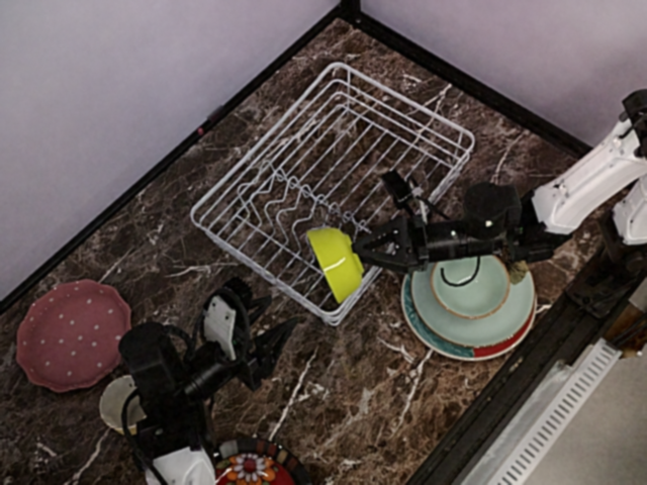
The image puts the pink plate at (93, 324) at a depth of 121 centimetres.
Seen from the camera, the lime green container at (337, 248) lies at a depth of 98 centimetres.
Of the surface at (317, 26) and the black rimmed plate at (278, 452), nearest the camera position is the black rimmed plate at (278, 452).
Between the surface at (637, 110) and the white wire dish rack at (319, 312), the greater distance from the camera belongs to the white wire dish rack at (319, 312).
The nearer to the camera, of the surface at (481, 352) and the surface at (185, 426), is the surface at (185, 426).
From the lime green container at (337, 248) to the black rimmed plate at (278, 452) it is 33 centimetres.
